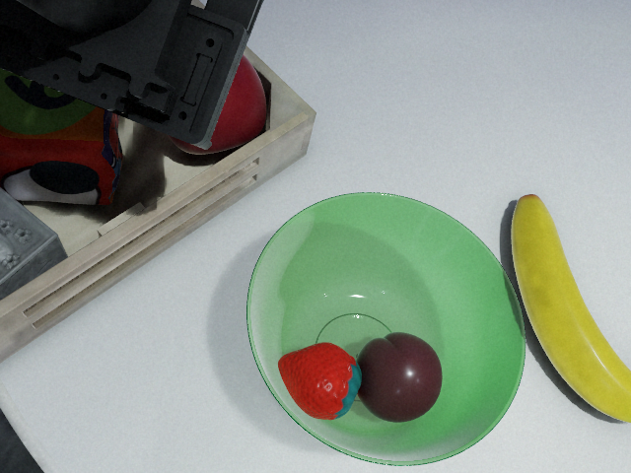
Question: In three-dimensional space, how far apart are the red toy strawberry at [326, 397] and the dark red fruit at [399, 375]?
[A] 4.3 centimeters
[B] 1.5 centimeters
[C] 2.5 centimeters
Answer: A

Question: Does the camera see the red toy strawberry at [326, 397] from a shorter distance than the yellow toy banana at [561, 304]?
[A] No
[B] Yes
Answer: B

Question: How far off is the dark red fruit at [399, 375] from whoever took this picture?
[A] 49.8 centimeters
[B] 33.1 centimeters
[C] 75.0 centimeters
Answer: B

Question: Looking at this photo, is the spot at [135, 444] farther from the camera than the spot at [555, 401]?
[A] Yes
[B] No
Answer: B

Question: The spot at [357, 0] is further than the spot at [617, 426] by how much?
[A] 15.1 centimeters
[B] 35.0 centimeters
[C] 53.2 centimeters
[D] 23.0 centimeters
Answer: A

